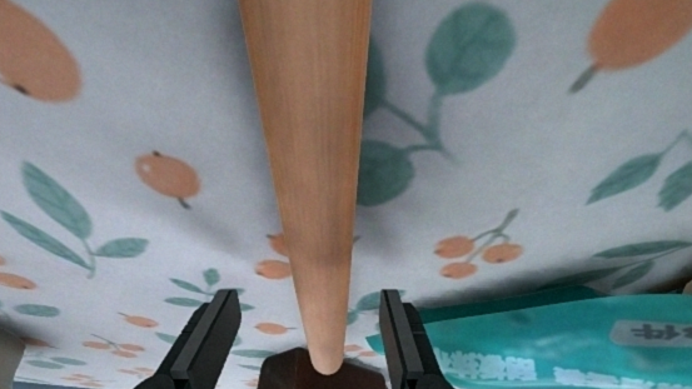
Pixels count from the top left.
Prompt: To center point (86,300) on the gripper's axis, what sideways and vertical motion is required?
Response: 15.6 cm to the left, 4.0 cm down

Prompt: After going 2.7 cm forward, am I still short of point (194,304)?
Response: yes

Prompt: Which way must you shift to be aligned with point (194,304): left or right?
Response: left

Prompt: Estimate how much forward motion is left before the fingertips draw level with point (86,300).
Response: 4.1 cm

